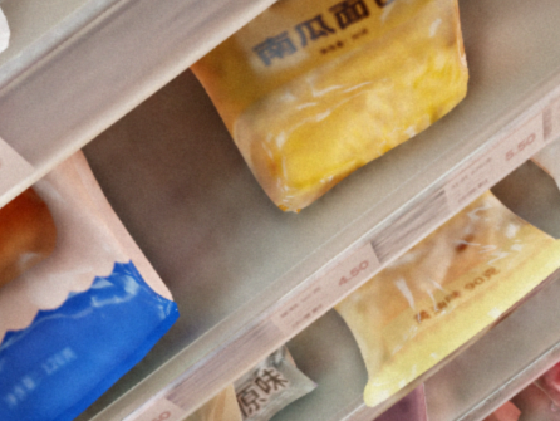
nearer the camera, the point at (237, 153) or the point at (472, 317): the point at (237, 153)
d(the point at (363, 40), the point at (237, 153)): 0.085 m
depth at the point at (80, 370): 0.288 m
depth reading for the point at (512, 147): 0.335 m
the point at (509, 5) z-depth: 0.361 m
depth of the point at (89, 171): 0.371 m
